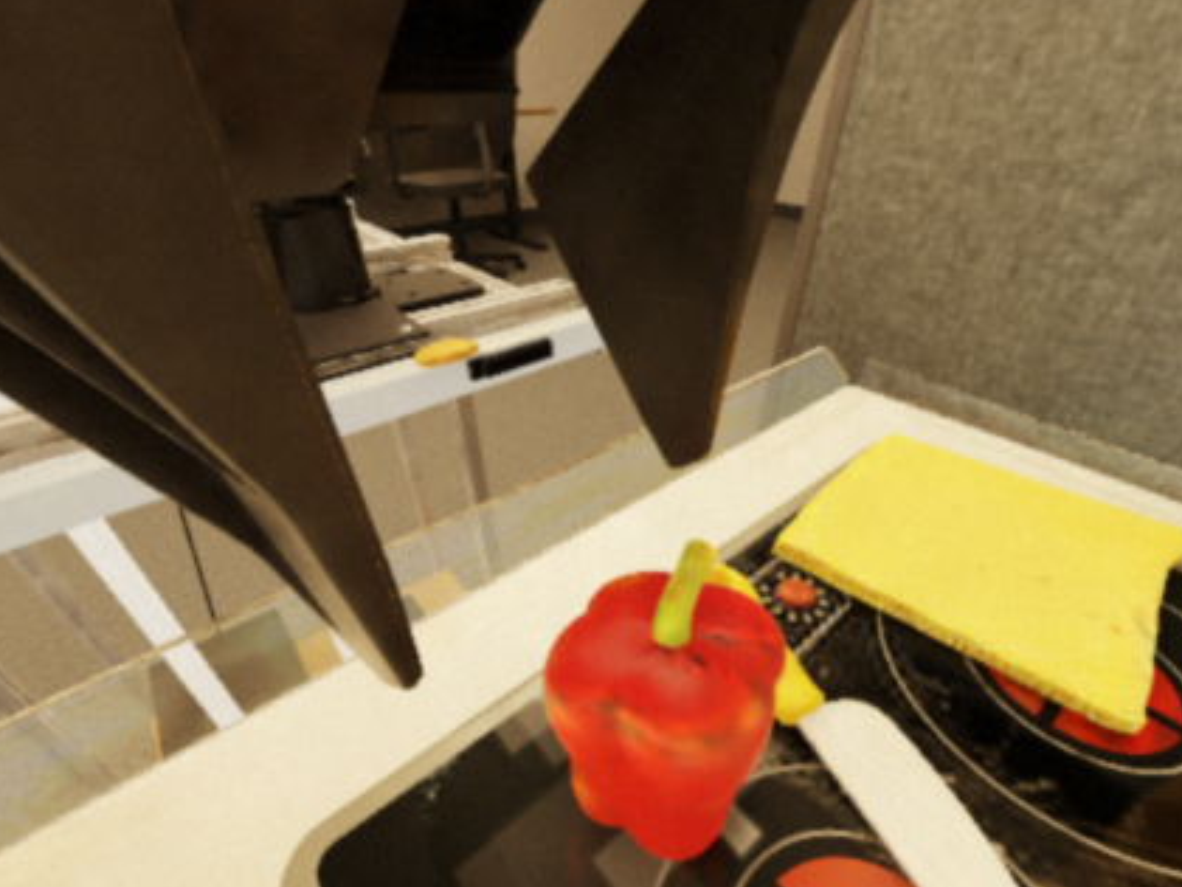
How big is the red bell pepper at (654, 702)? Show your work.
Real size ≈ 5.8 cm
Opposite edges: (591, 819), (718, 586)
Apparent size = √((718 − 591)² + (819 − 586)²) = 265 px
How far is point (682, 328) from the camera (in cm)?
11.3
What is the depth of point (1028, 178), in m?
0.34
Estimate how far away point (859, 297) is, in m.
0.45
